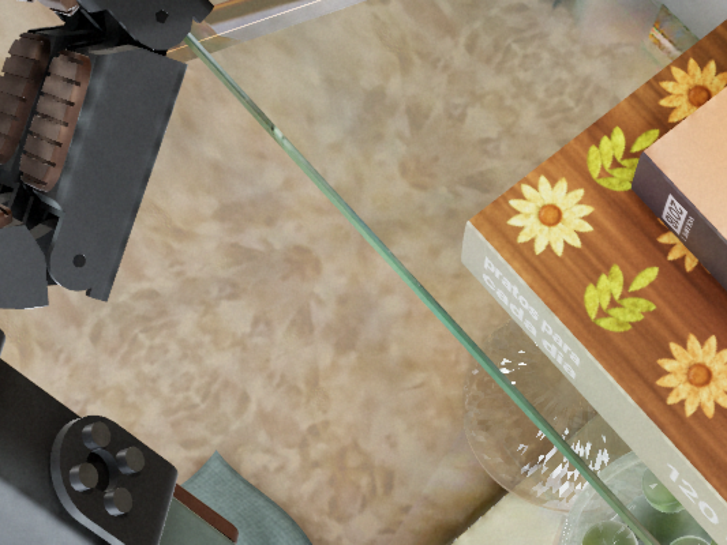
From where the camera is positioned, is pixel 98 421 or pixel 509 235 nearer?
pixel 98 421

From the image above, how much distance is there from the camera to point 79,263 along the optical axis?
0.410m

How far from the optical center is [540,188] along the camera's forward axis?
640 millimetres

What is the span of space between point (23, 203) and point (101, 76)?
36mm

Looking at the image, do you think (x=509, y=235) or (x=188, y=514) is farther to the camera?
(x=509, y=235)

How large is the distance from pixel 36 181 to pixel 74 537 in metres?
0.104

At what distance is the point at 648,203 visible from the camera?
0.635 metres

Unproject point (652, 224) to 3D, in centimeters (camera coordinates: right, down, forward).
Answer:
(8.1, -1.4, 63.7)

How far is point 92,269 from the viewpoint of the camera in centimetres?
41.0

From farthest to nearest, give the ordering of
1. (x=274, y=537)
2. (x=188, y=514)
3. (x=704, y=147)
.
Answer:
(x=274, y=537), (x=704, y=147), (x=188, y=514)

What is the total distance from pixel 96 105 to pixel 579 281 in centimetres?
25.2

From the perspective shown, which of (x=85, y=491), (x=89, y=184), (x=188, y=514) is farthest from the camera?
(x=89, y=184)

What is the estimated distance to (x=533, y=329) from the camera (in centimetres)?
64.7

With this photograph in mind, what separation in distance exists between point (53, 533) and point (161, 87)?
0.363ft

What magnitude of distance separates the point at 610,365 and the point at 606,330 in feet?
0.034

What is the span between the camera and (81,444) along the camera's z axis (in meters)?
0.324

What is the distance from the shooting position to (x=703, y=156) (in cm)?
61.6

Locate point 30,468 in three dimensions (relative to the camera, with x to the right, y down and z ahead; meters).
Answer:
(-0.047, 0.028, 0.320)

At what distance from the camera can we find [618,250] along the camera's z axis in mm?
634

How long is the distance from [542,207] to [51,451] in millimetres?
331

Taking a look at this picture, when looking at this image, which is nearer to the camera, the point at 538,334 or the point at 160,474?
the point at 160,474

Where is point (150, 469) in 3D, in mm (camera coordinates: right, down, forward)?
(-31, 29, 334)

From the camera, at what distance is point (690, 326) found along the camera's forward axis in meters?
0.626
